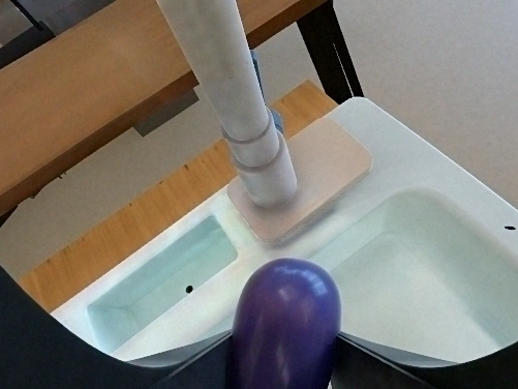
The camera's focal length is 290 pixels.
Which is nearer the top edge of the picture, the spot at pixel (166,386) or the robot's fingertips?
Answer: The robot's fingertips.
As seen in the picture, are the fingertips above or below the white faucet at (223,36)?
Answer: Below.
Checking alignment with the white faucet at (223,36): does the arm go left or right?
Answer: Left.
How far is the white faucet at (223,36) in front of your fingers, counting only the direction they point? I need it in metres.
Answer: Roughly 0.007 m.
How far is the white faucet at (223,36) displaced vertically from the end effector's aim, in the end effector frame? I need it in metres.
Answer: 0.106 m up.
